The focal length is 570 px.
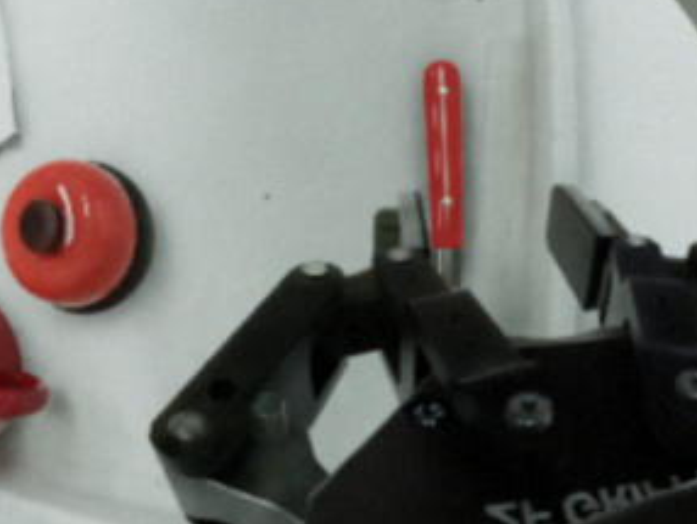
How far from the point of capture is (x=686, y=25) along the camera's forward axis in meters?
0.260

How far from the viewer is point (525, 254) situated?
0.801 ft

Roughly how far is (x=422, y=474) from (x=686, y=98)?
10.72 inches

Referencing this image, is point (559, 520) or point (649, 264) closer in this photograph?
point (559, 520)

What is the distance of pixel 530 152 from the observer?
0.246 m

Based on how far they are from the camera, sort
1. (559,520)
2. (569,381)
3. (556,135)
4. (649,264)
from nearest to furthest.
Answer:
1. (559,520)
2. (569,381)
3. (649,264)
4. (556,135)

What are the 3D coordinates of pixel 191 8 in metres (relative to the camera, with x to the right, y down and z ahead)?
(-0.080, -0.124, 0.258)

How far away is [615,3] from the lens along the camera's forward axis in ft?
0.857

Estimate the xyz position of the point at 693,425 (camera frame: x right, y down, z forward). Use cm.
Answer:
(4.6, 2.5, 6.7)

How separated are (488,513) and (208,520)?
4.7cm

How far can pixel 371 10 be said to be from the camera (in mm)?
257

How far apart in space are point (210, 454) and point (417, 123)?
20.4 centimetres

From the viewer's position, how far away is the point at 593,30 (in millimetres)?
261

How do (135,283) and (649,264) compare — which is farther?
(135,283)

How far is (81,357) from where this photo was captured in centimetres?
24.9

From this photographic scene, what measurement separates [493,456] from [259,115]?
213 millimetres

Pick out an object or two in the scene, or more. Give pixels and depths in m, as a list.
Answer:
- red kitchen timer [59,230]: 0.207 m
- red handled knife [439,149]: 0.241 m

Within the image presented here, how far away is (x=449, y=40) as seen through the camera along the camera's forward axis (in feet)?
0.838
